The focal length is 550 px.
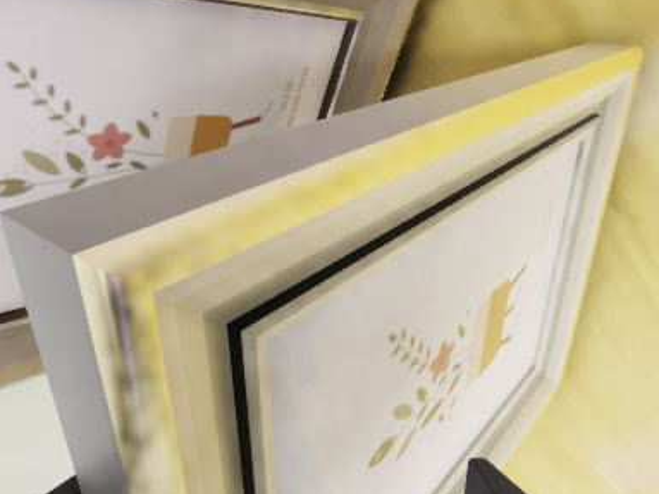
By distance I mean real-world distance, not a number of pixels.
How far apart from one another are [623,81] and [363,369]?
13.8 centimetres

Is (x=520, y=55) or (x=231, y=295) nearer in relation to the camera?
(x=231, y=295)

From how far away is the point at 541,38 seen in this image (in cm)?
19.3

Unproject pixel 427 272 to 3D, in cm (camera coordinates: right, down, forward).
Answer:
(2.1, 0.6, 11.7)

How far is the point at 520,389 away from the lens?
20.8 centimetres

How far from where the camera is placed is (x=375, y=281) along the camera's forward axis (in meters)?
0.101

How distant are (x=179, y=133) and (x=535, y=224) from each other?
111mm

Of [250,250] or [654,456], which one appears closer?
[250,250]

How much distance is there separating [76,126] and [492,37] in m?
0.143

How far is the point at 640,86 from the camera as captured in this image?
19.0 centimetres

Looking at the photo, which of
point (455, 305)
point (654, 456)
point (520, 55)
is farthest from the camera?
point (654, 456)

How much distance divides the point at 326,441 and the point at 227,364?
0.039 m

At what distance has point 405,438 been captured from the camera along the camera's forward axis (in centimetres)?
13.5

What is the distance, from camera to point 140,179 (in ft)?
0.214

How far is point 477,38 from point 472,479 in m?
0.159

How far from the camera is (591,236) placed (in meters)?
0.205

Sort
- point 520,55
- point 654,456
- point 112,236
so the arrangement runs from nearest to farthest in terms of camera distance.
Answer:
point 112,236 < point 520,55 < point 654,456

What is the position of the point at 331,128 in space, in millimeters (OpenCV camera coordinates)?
(0, -19, 87)

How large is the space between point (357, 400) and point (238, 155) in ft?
0.190

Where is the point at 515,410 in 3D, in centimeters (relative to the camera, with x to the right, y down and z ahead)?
(6.9, 6.1, 20.4)

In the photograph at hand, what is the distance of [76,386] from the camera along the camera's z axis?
0.060 meters

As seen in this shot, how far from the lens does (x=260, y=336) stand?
75mm
